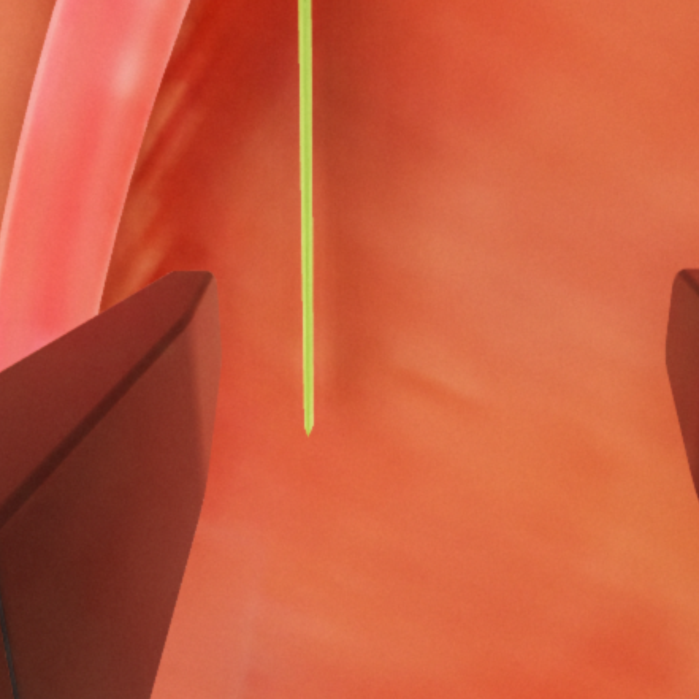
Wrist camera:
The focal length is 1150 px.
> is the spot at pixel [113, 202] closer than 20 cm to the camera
Yep.
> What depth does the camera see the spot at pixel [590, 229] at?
Around 13.3 cm.
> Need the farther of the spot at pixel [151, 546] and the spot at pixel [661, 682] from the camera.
The spot at pixel [661, 682].
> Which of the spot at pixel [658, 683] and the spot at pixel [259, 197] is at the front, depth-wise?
The spot at pixel [259, 197].
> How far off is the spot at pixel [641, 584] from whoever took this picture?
Around 15.8 cm.
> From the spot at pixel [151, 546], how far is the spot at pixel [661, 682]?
Around 10.2 cm.
